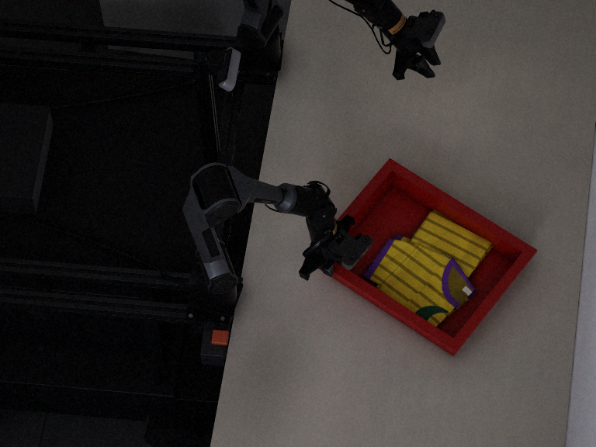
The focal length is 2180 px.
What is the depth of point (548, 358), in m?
4.408
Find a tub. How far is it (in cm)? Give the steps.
Location: (387, 209)
Edge pixels: (348, 207), (495, 303)
Span in the image = sqrt((495 - 348)^2 + (303 - 207)^2) = 176 px
Physical span ≈ 37.2 cm
Distance = focal length * physical span / span in the image = 2180 * 37.2 / 176 = 460.8 cm
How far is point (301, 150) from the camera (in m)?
4.665
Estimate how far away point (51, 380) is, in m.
4.966
